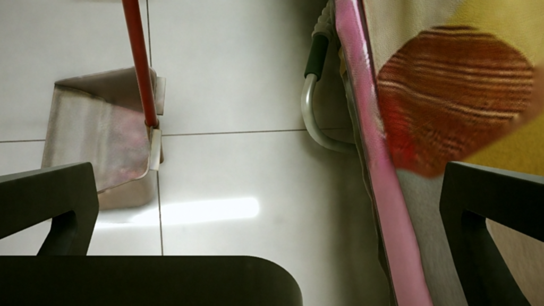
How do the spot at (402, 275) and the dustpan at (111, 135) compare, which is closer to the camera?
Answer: the spot at (402, 275)
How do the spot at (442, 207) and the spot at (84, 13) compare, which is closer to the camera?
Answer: the spot at (442, 207)
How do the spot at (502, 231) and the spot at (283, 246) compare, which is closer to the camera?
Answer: the spot at (502, 231)
